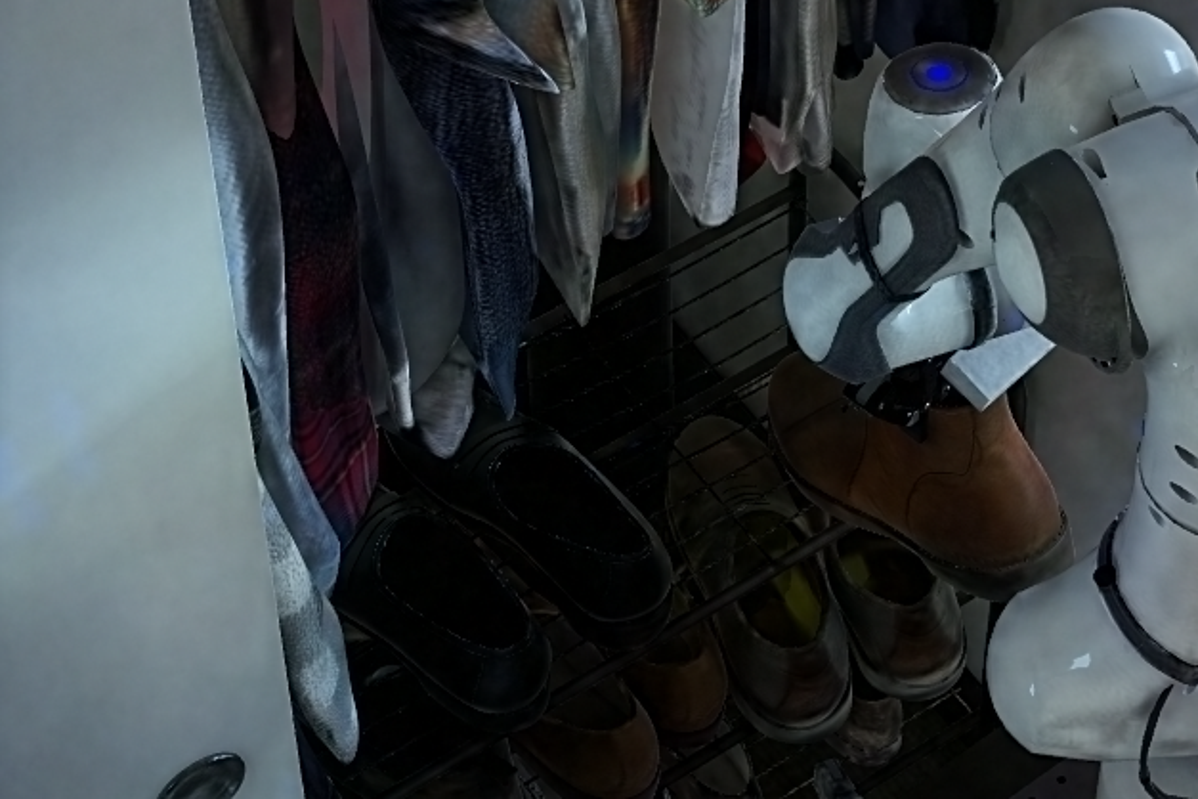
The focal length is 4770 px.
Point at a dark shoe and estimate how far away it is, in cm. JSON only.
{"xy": [509, 482], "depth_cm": 351.4}
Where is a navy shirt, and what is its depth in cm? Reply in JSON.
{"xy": [490, 180], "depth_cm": 296.4}
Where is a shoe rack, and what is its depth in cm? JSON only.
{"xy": [702, 612], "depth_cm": 346.7}
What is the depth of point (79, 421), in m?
2.522
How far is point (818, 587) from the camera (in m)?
3.615
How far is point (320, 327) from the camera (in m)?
2.971
